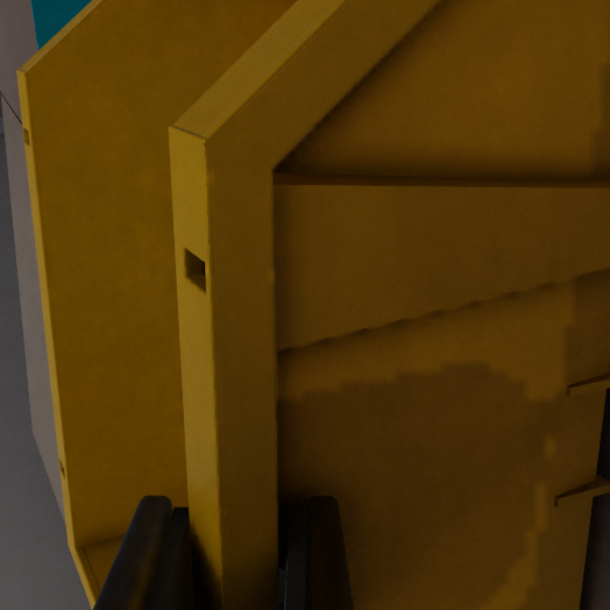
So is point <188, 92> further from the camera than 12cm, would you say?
Yes.
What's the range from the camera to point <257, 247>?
About 7.8cm.
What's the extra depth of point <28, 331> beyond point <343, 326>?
About 67.0cm.
